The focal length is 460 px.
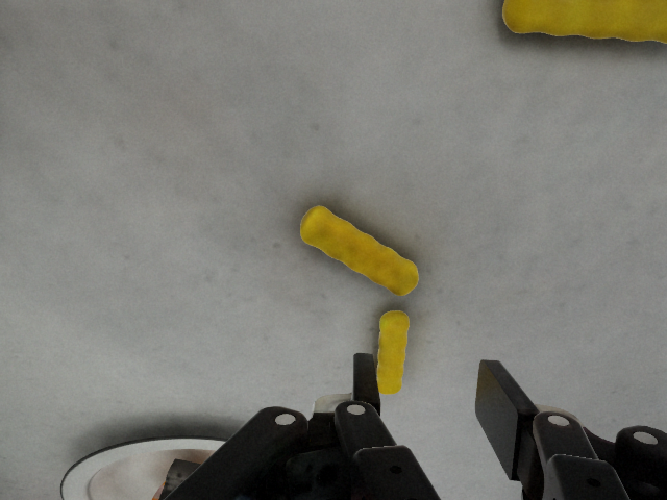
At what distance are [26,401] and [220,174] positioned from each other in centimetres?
18.6

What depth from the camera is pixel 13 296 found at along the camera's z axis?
19.7 centimetres

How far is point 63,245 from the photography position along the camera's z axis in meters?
0.180

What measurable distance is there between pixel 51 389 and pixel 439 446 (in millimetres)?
223

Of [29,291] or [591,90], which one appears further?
[29,291]

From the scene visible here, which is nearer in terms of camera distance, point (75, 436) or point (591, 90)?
point (591, 90)

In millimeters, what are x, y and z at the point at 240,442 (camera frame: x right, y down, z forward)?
(-21, 43, 103)

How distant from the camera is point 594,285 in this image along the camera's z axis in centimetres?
19.9

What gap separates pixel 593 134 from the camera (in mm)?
154

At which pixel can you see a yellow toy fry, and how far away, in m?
(388, 360), 0.211 m

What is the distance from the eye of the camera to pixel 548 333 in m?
0.218

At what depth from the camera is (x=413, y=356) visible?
227 mm

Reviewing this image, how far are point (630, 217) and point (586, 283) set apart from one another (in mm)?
35

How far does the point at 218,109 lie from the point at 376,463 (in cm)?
11.3

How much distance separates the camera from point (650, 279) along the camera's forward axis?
0.197 meters

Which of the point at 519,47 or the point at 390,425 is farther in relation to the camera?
the point at 390,425

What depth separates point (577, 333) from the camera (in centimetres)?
21.8

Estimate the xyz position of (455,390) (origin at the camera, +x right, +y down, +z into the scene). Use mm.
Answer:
(66, 75, 246)
